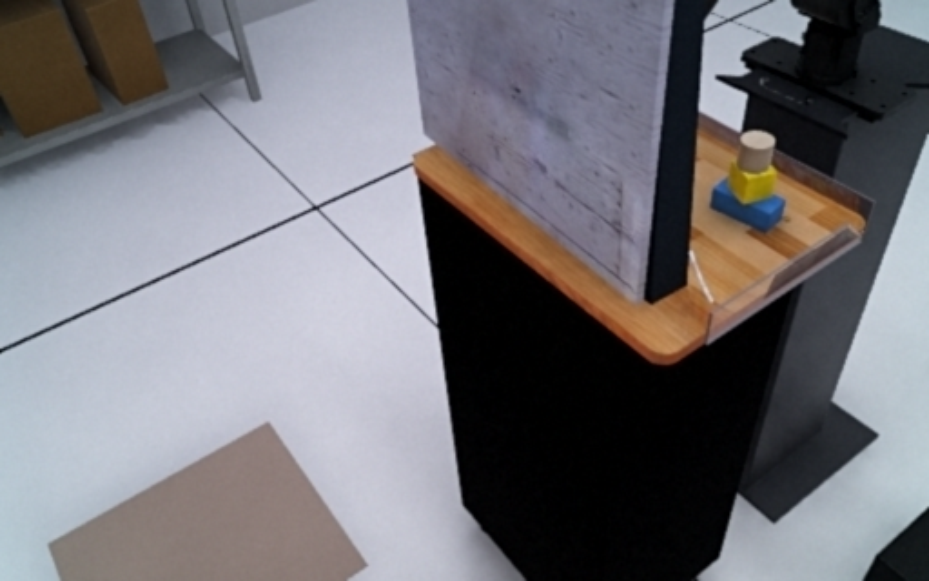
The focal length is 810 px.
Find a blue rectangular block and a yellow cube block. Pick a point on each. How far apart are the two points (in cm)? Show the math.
Blue rectangular block: pixel (764, 216), depth ≈ 77.8 cm
Yellow cube block: pixel (741, 180), depth ≈ 77.5 cm
Gap in the image plane ≈ 4.2 cm
Depth gap = 77.8 − 77.5 = 0.3 cm
Straight-line distance = √(gap in the image plane² + depth gap²) = √(4.2² + 0.3²) = 4.2 cm
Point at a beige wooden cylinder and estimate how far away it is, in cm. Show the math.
Position in the image: (752, 147)
Edges: (751, 173), (759, 130)
Size in pixels = √((759 − 751)² + (173 − 130)²) = 44 px
True size ≈ 4.2 cm
Distance = focal length × true size / size in pixels = 810 × 4.2 / 44 = 77.3 cm
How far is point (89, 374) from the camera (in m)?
1.76
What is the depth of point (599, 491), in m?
0.91
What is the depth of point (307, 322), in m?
1.83
